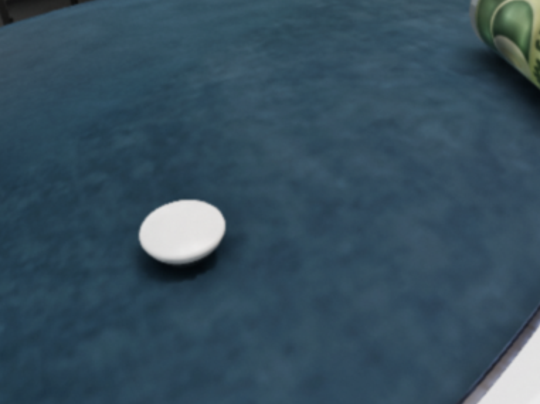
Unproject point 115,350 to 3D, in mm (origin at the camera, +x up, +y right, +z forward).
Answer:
(-43, -44, 122)

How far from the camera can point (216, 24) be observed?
35.1 cm

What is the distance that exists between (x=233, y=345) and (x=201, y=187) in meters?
0.07

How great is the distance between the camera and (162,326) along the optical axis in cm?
12.9

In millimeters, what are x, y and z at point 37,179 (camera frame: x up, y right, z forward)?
(10, -106, 192)

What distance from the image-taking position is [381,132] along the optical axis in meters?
0.21

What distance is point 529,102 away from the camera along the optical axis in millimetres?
227

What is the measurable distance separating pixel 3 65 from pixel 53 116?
5.66 inches

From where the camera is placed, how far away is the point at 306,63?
27.5 centimetres

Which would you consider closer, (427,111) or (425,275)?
(425,275)

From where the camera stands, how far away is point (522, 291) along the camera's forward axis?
0.424 feet

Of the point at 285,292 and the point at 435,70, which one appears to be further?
the point at 435,70

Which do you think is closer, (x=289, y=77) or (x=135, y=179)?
(x=135, y=179)

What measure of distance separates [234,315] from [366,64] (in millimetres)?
195

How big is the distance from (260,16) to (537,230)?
0.29 meters

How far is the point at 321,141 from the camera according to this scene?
0.666 feet

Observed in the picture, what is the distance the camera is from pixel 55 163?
0.20 metres
